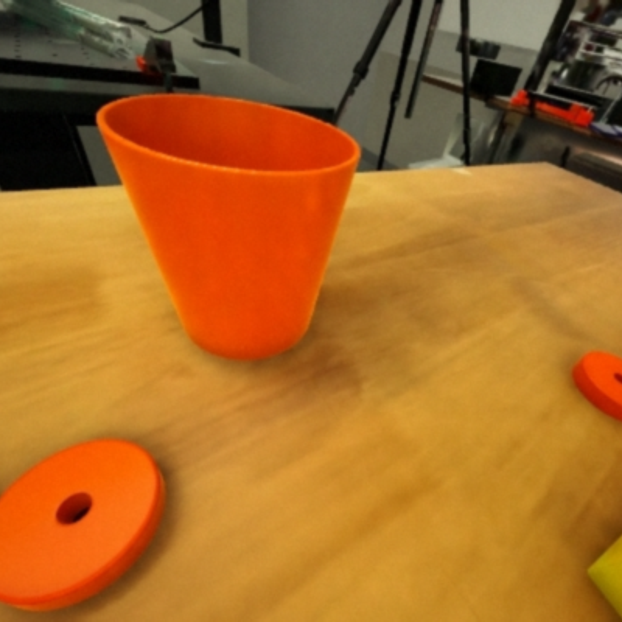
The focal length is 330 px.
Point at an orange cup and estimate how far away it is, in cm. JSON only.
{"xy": [268, 221], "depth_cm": 9.0}
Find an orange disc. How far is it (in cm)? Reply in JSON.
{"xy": [28, 559], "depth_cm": 7.5}
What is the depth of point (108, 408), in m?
0.114
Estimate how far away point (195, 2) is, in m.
1.297
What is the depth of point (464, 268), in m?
0.236
